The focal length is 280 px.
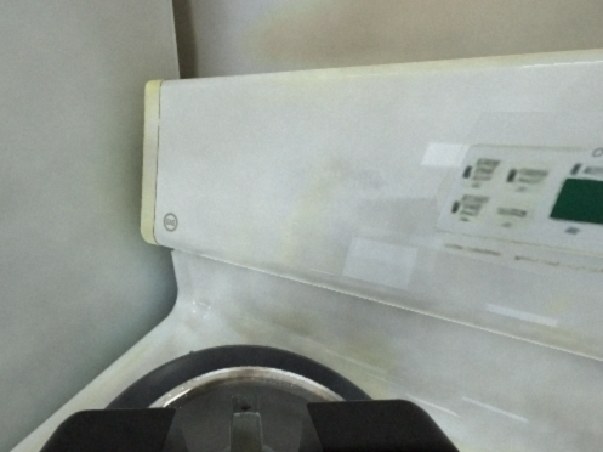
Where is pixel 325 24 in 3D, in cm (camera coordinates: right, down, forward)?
(1.0, -24.1, 41.4)

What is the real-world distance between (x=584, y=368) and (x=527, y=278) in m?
0.108

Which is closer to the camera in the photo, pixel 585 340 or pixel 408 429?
pixel 408 429

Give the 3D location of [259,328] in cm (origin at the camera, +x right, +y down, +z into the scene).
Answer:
(-6.2, 13.1, 31.9)

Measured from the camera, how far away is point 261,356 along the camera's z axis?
8.45 inches

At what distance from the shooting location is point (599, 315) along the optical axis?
0.191 meters

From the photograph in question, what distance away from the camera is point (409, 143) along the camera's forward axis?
211 millimetres

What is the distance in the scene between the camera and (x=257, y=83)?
23.2 cm

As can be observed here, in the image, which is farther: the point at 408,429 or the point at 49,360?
the point at 49,360

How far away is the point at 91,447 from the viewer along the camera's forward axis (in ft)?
0.096

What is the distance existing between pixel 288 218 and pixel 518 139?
0.453ft

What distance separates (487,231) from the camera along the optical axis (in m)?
0.202

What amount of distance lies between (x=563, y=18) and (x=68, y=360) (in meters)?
0.594

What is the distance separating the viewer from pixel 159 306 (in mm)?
349

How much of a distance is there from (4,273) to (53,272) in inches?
1.54

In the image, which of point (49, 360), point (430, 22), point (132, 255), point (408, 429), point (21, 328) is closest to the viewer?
point (408, 429)

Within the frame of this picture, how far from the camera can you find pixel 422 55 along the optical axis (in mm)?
401

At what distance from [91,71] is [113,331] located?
271 millimetres

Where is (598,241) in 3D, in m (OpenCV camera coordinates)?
(0.146, 0.015, 0.191)

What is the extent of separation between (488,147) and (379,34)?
27.0 centimetres

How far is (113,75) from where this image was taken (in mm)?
254

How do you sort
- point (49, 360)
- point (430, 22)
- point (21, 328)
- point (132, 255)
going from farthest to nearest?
point (430, 22)
point (132, 255)
point (49, 360)
point (21, 328)

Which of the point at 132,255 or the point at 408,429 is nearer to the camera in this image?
the point at 408,429
